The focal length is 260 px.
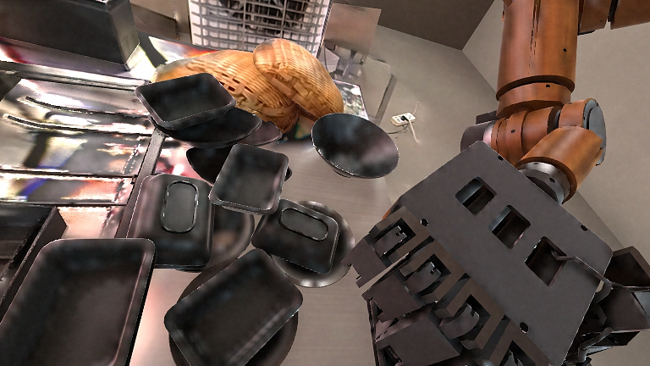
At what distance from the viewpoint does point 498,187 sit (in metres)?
0.207

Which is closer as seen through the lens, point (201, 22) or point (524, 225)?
point (524, 225)

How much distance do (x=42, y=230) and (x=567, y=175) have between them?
44.5 centimetres

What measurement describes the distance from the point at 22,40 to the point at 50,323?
474 mm

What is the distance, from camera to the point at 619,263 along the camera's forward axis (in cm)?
18.9

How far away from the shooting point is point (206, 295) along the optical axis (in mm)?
220

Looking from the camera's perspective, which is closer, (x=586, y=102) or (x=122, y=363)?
(x=122, y=363)

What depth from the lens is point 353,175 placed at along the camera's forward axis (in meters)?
0.343

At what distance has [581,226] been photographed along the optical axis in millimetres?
203

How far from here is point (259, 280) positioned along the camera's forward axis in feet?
0.825

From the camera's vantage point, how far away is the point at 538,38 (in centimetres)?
33.8

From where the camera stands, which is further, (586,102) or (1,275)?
(586,102)

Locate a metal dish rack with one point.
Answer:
[146, 169]

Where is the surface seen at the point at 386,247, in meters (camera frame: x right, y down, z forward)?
(0.039, 0.041, 0.167)

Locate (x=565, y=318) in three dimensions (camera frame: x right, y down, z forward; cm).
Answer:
(14.5, 8.1, 15.8)

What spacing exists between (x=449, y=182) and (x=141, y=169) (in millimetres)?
300

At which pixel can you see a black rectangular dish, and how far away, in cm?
[183, 231], 22.5 cm

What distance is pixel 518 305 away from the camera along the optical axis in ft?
0.515

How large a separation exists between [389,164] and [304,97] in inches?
6.50

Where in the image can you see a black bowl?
(355, 158)
